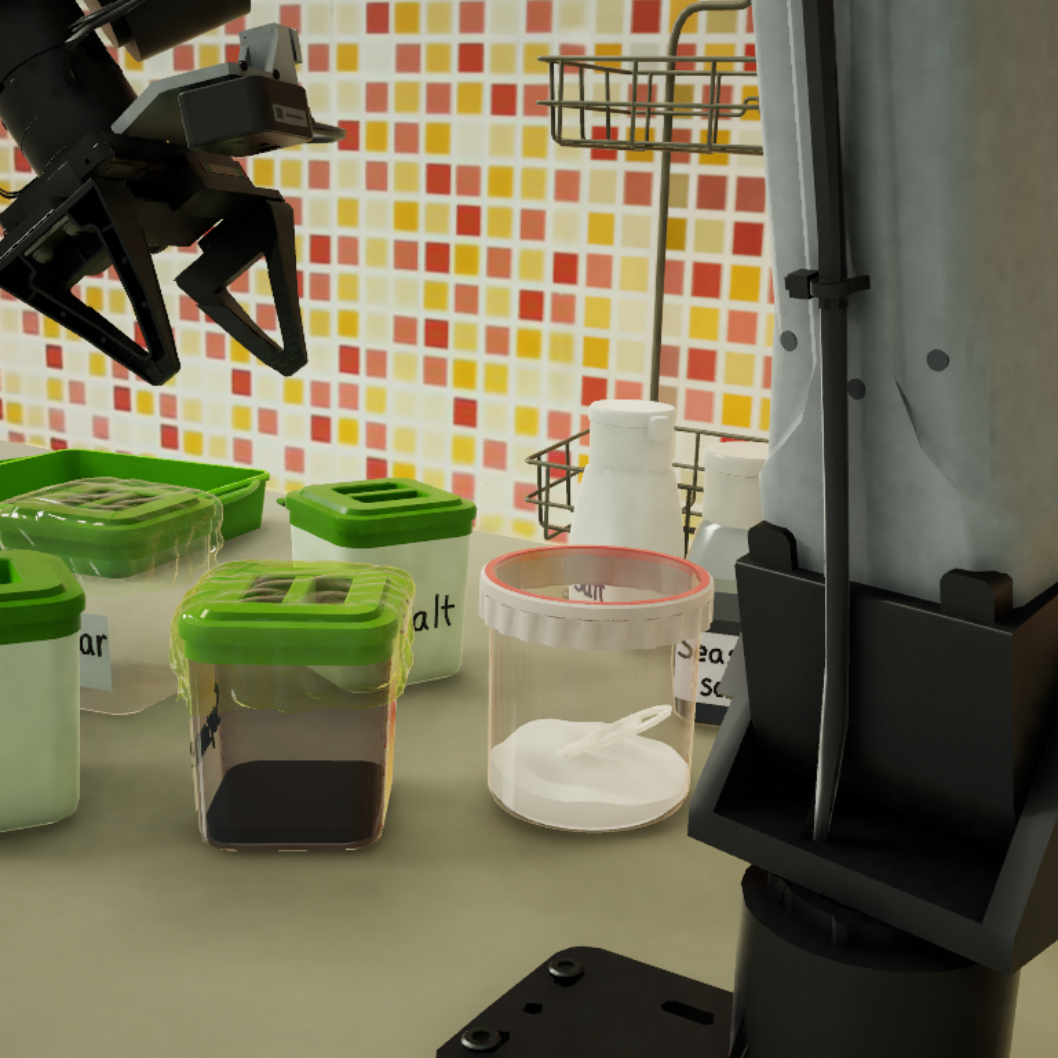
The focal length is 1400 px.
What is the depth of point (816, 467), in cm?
27.9
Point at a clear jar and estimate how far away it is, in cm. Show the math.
Location: (599, 719)
Opposite edges: (487, 727), (692, 734)
Apparent size = sqrt((692 - 487)**2 + (734 - 727)**2) = 205 px
True size ~ 7.5 cm
Distance = focal length * true size / apparent size = 1400 * 7.5 / 205 = 51.2 cm
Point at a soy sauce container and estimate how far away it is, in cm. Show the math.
Location: (345, 659)
Opposite edges: (287, 849), (293, 560)
Apparent size = sqrt((293 - 287)**2 + (849 - 560)**2) = 289 px
True size ~ 10.1 cm
Distance = focal length * true size / apparent size = 1400 * 10.1 / 289 = 48.9 cm
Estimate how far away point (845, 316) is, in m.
0.256
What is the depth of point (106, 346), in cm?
59.1
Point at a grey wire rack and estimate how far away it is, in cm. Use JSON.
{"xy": [655, 376], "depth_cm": 84.6}
